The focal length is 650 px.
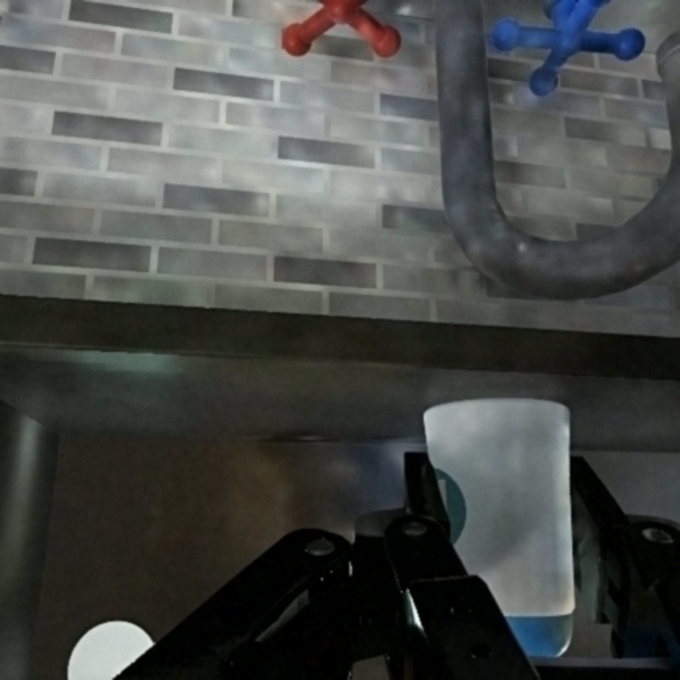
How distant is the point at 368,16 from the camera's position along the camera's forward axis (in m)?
0.240

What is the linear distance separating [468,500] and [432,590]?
5.1 cm

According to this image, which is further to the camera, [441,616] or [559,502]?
[559,502]

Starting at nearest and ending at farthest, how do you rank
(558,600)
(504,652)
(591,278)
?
(504,652) → (558,600) → (591,278)

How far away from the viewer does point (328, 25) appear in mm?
240

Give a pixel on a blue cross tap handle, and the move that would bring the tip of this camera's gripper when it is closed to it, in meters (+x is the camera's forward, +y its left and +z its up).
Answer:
(514, 33), offset (0.078, -0.027, 0.153)

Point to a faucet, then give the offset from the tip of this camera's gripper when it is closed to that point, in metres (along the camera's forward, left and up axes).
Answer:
[501, 255], offset (0.037, -0.012, 0.064)

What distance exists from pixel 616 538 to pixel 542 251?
96mm

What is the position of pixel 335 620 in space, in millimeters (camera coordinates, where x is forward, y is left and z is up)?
(115, 1, -50)

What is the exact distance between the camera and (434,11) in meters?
0.244

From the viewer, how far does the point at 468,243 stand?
21.1cm

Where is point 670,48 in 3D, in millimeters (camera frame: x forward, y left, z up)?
(193, -98, 86)

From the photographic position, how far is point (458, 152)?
21.9cm

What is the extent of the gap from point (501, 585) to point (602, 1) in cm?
20.0

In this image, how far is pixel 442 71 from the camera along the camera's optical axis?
232 mm

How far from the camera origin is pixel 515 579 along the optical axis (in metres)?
0.135

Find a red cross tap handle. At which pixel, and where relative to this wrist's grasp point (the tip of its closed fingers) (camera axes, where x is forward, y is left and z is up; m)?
(338, 13), offset (0.066, 0.039, 0.155)

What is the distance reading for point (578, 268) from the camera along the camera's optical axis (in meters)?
0.190

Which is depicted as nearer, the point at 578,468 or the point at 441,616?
the point at 441,616
